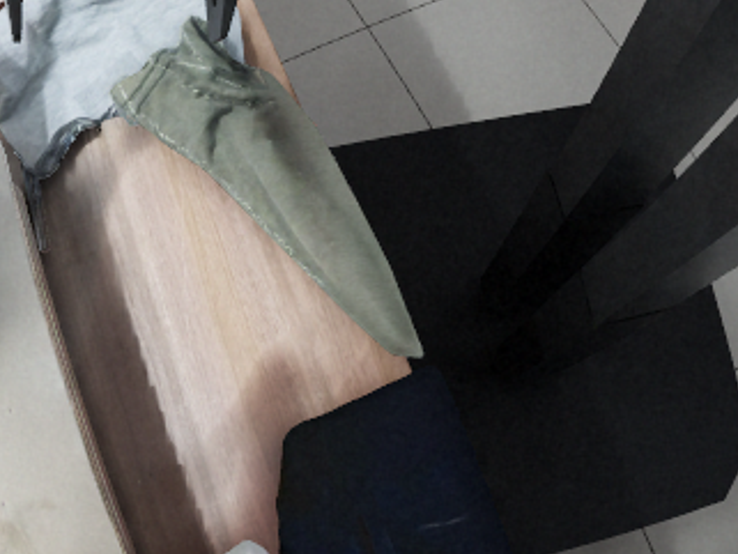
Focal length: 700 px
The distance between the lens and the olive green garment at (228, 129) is 41.4 centimetres.
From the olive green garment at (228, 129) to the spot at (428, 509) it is 24.9 centimetres.
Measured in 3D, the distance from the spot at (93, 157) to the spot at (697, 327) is 82.8 centimetres.
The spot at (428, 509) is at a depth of 36.2 centimetres.
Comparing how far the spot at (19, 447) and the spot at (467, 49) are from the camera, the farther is the spot at (467, 49).
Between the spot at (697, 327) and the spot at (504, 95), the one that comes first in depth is the spot at (697, 327).
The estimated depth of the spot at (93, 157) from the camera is 43.2 centimetres.
